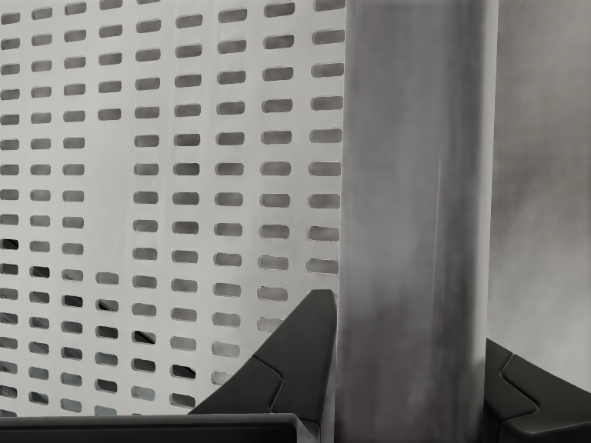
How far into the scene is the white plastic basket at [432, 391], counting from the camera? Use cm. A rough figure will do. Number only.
6

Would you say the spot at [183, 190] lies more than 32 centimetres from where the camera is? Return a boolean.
False

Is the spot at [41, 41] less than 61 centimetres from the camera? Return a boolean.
True

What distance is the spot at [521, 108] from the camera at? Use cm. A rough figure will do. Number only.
22

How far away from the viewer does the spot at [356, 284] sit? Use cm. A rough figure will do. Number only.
6

